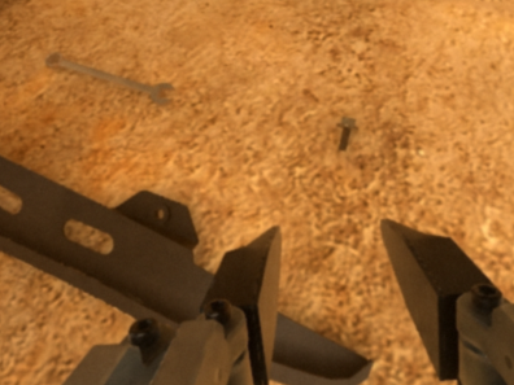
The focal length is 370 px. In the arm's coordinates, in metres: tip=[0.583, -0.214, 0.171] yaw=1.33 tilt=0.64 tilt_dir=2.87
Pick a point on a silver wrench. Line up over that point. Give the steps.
Silver wrench: at (168, 87)
Spot straight below the gripper: (323, 277)
Offset right in the image ≈ -0.129 m
Offset up in the image ≈ 0.178 m
Image right, in the arm's axes = (cos(yaw), sin(yaw)) = (cos(1.33), sin(1.33)) = (0.238, 0.971)
Image up, in the arm's axes = (-sin(yaw), cos(yaw)) = (-0.971, 0.238)
Move = offset right × image right + offset up × image up = -0.129 × (0.238, 0.971) + 0.178 × (-0.971, 0.238) = (-0.204, -0.083) m
Goal = tip + move = (0.583, -0.214) + (-0.204, -0.083) = (0.379, -0.297) m
Distance to move = √((-0.204)² + (-0.083)²) = 0.220 m
Lined up already (within 0.02 m)? 0.220 ≥ 0.02, so no
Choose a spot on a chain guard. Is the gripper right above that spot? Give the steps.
Chain guard: at (157, 279)
Spot straight below the gripper: (323, 277)
Offset right in the image ≈ -0.119 m
Offset up in the image ≈ 0.005 m
Image right, in the arm's axes = (cos(yaw), sin(yaw)) = (cos(1.33), sin(1.33)) = (0.238, 0.971)
Image up, in the arm's axes = (-sin(yaw), cos(yaw)) = (-0.971, 0.238)
Move = offset right × image right + offset up × image up = -0.119 × (0.238, 0.971) + 0.005 × (-0.971, 0.238) = (-0.033, -0.114) m
Goal = tip + move = (0.583, -0.214) + (-0.033, -0.114) = (0.550, -0.328) m
Distance to move = √((-0.033)² + (-0.114)²) = 0.119 m
Lined up (within 0.02 m)? 0.119 ≥ 0.02, so no
